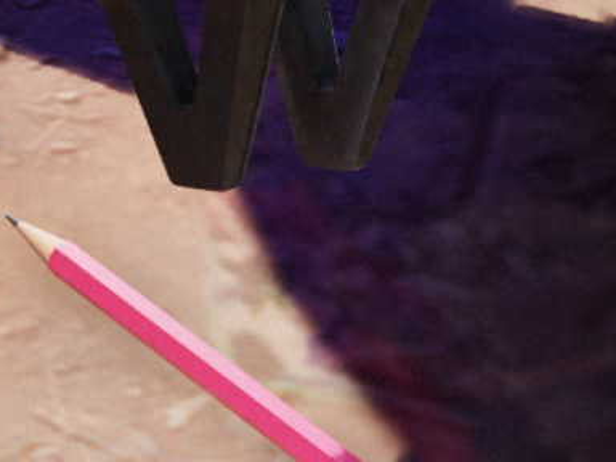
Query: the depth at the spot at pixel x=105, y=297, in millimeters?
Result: 528mm.
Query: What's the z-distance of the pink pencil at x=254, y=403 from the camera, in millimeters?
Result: 502mm.
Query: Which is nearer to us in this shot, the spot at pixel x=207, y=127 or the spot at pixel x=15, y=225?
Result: The spot at pixel x=207, y=127.
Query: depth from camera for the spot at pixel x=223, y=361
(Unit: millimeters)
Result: 511mm.
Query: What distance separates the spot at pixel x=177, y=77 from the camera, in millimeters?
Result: 481mm.
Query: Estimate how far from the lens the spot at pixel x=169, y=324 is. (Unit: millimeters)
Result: 519mm.
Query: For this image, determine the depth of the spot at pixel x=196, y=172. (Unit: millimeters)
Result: 480mm.
